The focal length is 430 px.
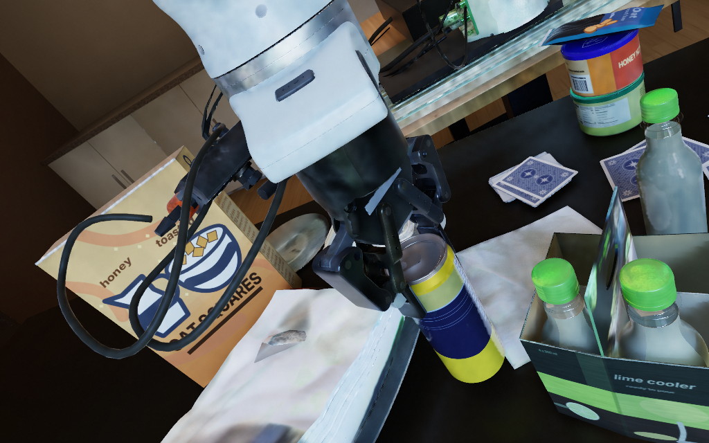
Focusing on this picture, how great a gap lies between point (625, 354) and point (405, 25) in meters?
0.966

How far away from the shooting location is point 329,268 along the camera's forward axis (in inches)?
10.55

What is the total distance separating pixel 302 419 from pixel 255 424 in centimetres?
5.9

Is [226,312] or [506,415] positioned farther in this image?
[226,312]

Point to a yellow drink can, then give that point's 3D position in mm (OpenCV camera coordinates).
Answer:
(423, 268), at (53, 36, 331)

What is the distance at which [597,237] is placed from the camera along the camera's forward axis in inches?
13.48

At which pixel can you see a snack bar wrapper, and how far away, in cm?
[591, 31], 53.1 cm

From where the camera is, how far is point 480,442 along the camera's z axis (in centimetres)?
37.8

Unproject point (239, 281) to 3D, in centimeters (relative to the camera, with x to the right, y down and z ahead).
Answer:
(-5.7, 3.0, 21.3)

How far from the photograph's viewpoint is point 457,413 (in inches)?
16.05

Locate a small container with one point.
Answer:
[603, 70]

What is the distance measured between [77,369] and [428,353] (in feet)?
2.513

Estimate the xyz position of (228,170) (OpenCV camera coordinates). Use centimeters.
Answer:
(-8.5, -3.4, 28.7)

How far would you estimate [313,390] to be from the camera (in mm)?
401

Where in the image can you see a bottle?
(660, 168)

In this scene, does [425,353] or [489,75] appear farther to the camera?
[489,75]

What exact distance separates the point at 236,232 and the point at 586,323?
440mm

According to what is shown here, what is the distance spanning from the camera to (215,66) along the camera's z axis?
8.63 inches

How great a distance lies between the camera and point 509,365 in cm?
41.7

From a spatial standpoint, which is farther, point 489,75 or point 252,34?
point 489,75

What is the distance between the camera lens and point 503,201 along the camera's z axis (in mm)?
599
